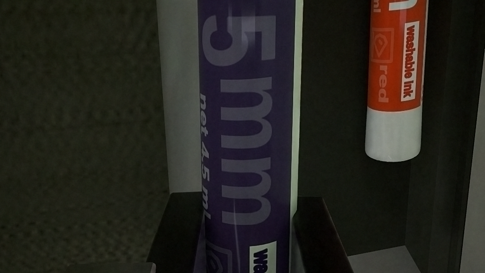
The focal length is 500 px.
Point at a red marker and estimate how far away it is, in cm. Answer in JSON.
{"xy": [403, 66], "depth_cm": 14.0}
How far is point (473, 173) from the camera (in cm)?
15.7
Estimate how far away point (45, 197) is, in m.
1.032
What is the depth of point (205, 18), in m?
0.076
